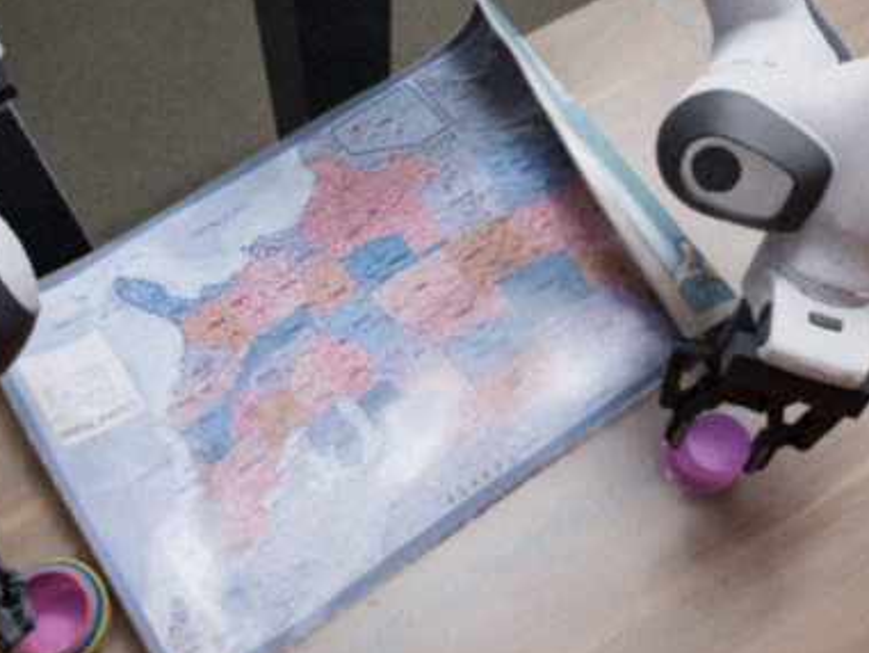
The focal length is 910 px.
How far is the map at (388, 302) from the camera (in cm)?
83.2
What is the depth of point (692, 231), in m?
0.900
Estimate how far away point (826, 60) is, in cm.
62.3
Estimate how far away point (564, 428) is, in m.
0.819
